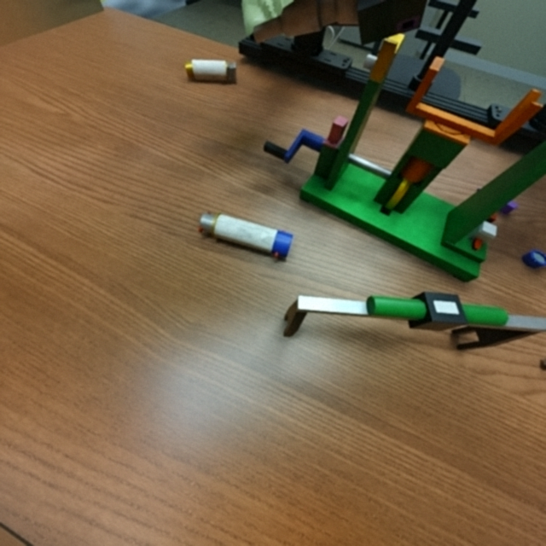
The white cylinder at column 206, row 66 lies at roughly 42.7 centimeters from the camera.
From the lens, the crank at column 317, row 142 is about 28.8 centimeters away.
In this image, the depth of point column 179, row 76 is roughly 44.9 centimeters.
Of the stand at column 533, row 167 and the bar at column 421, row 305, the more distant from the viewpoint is the stand.
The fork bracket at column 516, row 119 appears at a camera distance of 17.8 centimeters.
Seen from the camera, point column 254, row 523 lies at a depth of 16.1 centimeters.
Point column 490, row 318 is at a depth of 15.2 centimeters.
